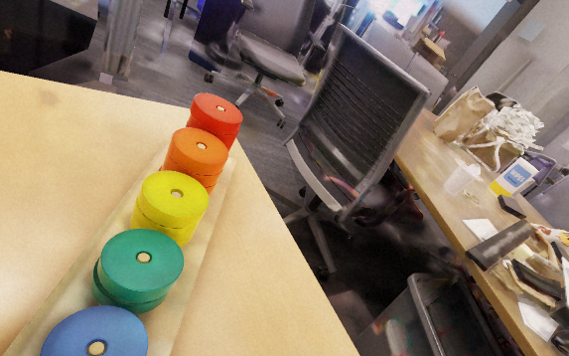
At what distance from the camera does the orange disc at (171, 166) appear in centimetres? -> 20.9 cm.
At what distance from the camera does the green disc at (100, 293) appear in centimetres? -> 14.8 cm.
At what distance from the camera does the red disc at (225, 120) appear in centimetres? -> 23.4 cm.
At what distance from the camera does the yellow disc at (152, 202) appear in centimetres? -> 17.3 cm.
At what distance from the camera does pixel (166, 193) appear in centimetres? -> 18.3 cm.
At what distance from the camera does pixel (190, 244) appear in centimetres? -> 20.3 cm.
